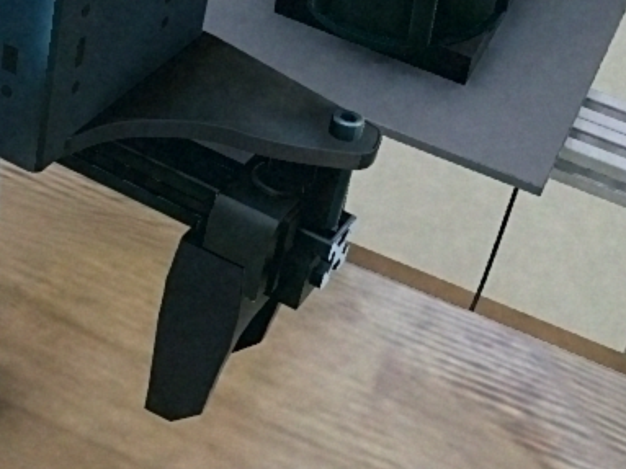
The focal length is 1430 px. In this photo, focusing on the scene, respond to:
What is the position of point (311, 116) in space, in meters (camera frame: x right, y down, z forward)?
(0.000, -0.018, 0.224)

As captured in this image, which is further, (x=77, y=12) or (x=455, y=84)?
(x=455, y=84)

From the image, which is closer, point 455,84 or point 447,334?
point 447,334

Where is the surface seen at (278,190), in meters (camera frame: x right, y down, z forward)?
(-0.005, -0.007, 0.228)

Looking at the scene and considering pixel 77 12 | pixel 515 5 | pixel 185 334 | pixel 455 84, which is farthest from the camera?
pixel 515 5

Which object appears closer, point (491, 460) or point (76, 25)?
point (76, 25)

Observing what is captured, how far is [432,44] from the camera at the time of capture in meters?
0.569

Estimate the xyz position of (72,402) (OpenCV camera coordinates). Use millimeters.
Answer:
(-78, 54, 463)

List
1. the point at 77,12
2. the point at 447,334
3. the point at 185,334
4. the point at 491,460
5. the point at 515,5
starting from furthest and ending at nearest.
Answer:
1. the point at 515,5
2. the point at 447,334
3. the point at 491,460
4. the point at 185,334
5. the point at 77,12

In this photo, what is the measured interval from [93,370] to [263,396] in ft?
0.186

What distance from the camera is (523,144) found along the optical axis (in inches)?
22.04

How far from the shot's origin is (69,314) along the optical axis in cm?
48.6

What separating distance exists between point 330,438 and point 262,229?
9.90 inches

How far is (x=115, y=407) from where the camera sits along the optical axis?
1.521 feet

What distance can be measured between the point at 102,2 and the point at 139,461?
27.7cm

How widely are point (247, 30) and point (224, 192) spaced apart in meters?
0.368

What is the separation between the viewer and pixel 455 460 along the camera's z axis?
0.466 m

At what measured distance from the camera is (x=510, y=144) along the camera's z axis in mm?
559

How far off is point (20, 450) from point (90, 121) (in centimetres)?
26.1

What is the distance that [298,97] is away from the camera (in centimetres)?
22.7

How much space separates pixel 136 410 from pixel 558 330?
2.607 feet

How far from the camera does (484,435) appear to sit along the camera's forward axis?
473 millimetres

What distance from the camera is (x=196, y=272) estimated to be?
231 millimetres
